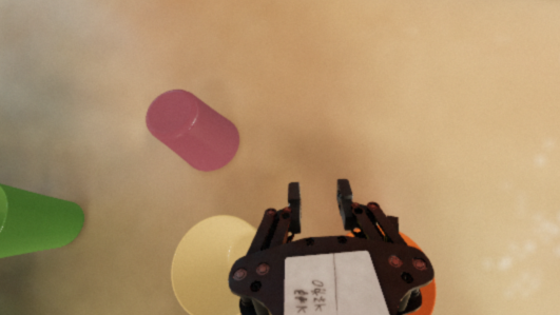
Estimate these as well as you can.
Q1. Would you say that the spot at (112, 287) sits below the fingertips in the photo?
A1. Yes.

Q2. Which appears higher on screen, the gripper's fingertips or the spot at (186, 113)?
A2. The spot at (186, 113).

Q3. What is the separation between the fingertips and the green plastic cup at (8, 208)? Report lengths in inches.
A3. Around 11.6 inches.

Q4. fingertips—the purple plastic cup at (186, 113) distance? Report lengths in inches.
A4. Around 6.2 inches.

